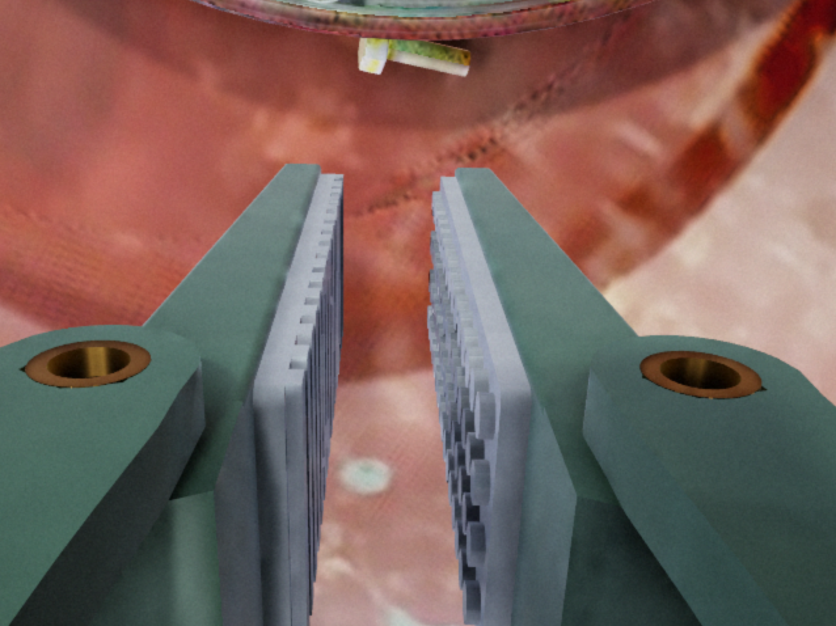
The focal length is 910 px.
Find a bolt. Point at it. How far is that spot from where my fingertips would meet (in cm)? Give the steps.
Where the fingertips would meet: pixel (386, 260), depth ≈ 12.0 cm
Bolt: pixel (371, 53), depth ≈ 14.1 cm
Forward = object depth - fingertip depth = 14.1 - 12.0 = 2.1 cm
Right of the fingertips ≈ -0.3 cm
Down from the fingertips ≈ -3.5 cm
Total distance = sqrt(forward^2 + right^2 + down^2) = sqrt(2.1^2 + (-0.3)^2 + (-3.5)^2) = 4.1 cm
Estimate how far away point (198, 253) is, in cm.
15.9
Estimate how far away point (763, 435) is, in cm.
4.0
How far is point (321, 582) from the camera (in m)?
0.182
